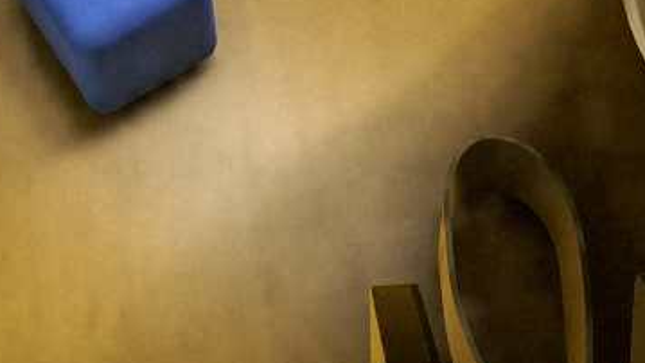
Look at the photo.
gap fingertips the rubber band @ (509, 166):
49 millimetres
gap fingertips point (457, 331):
27 millimetres
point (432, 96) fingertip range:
69 millimetres
